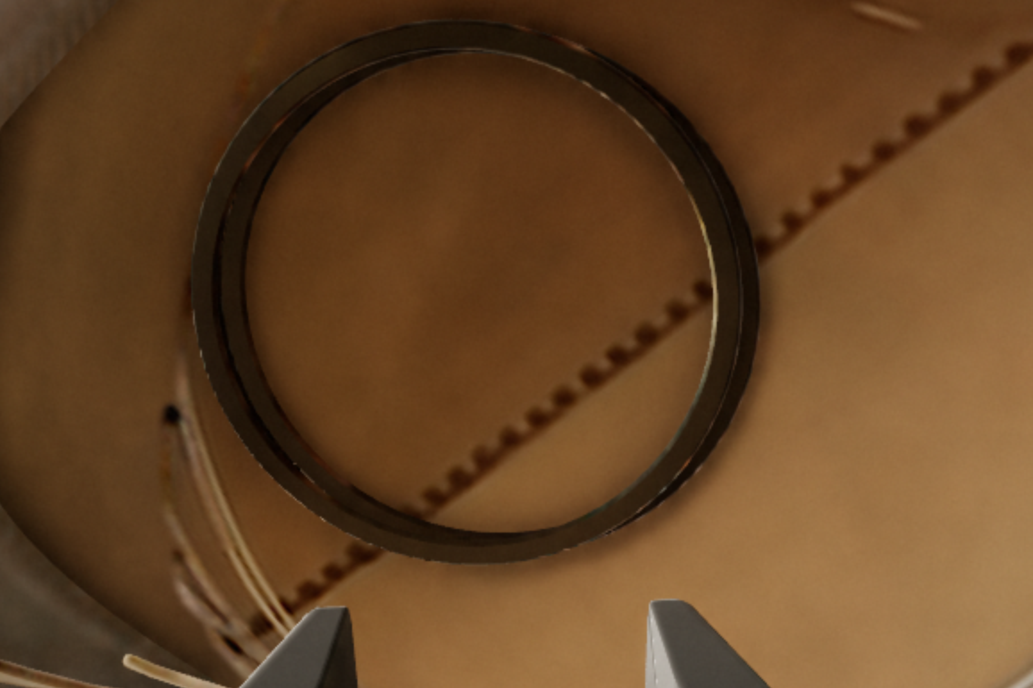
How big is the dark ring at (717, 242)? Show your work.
Actual span ~ 9.3 cm
Edges: (191, 292), (741, 292)
Span in pixels = 741 - 191 = 550 px
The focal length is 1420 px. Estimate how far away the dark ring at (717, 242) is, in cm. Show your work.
Distance = focal length * actual span / span in pixels = 1420 * 9.3 / 550 = 24.0 cm
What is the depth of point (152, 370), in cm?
25.6
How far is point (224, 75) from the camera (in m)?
0.238
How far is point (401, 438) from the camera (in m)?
0.253
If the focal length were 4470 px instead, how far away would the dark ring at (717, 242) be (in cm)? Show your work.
Distance = focal length * actual span / span in pixels = 4470 * 9.3 / 550 = 75.6 cm
